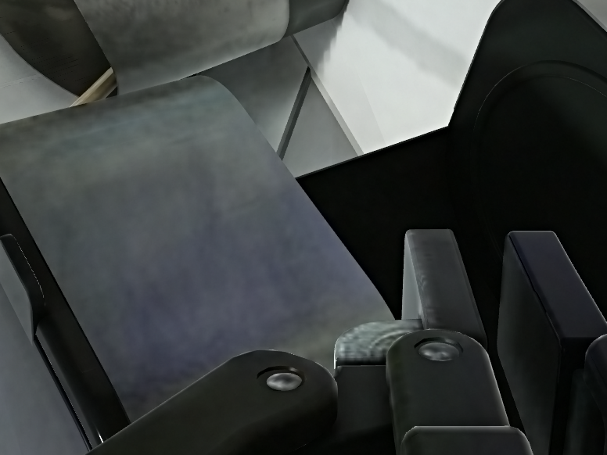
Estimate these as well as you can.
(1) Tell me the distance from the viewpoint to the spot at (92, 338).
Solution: ~25.2 centimetres.
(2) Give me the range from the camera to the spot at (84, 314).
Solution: ~25.6 centimetres.
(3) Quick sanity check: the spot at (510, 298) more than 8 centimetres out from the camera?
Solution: Yes.
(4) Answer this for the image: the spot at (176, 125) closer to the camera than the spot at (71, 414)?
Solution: No.
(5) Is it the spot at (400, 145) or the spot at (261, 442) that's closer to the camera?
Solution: The spot at (261, 442).
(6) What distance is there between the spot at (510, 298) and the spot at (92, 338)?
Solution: ~11.8 centimetres.
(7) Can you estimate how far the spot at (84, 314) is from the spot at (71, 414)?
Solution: ~2.3 centimetres.
